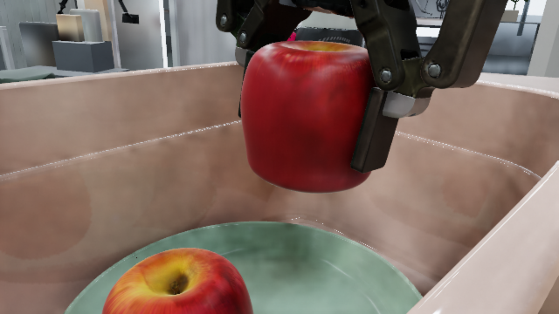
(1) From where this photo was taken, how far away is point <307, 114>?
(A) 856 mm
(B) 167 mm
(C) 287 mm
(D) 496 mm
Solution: (B)
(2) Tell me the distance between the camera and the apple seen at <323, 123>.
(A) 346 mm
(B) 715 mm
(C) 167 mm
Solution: (C)
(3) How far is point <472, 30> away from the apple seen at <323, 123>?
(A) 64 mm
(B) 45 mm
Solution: (A)
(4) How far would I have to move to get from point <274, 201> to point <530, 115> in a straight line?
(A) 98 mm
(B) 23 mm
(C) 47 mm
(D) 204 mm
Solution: (D)
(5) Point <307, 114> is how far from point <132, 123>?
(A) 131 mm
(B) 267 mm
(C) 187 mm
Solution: (A)
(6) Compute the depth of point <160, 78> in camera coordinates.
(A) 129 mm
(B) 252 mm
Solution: (B)
